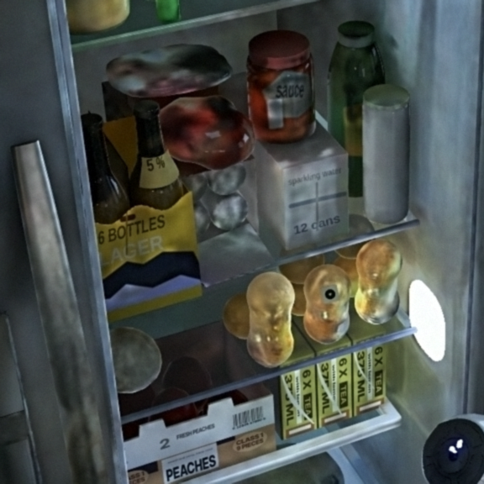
A grasp on the slim can @ (391, 120) requires a jaw opening of about 6 cm.
In the real world, the longest dimension of the slim can @ (391, 120) is about 17 cm.
Measured from the camera, the white carton @ (311, 180) is 162 cm away.
